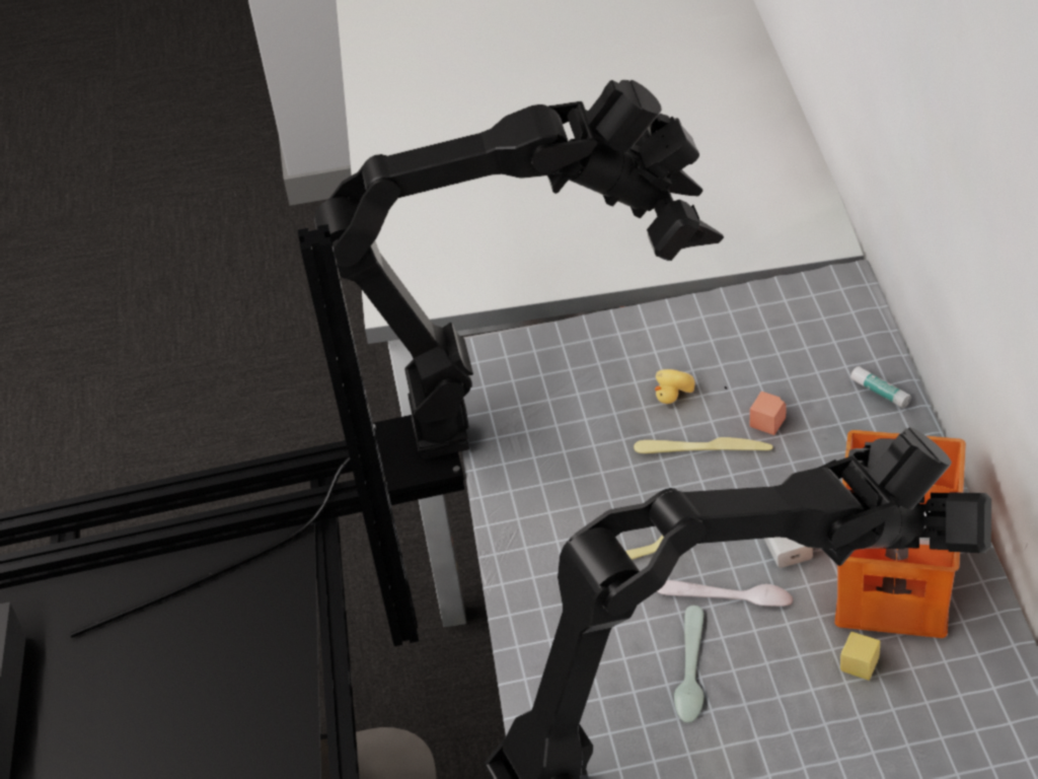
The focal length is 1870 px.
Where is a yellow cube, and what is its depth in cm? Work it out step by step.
Pixel: (855, 660)
Opposite edges: (853, 675), (866, 636)
Span in pixels = sqrt((866 - 853)**2 + (675 - 636)**2) = 41 px
Real span ~ 4.7 cm
Distance from the camera = focal length * real span / span in pixels = 1870 * 4.7 / 41 = 214.4 cm
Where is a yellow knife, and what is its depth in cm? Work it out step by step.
Pixel: (647, 444)
Opposite edges: (633, 446), (764, 443)
Span in pixels = sqrt((764 - 633)**2 + (446 - 443)**2) = 131 px
Real span ~ 16.5 cm
Distance from the camera = focal length * real span / span in pixels = 1870 * 16.5 / 131 = 235.5 cm
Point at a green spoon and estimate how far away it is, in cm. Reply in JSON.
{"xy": [686, 701], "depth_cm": 208.8}
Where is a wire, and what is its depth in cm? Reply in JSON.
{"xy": [340, 469], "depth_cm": 236.8}
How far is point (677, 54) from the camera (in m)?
2.96
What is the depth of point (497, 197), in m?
2.76
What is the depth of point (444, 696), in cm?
302.6
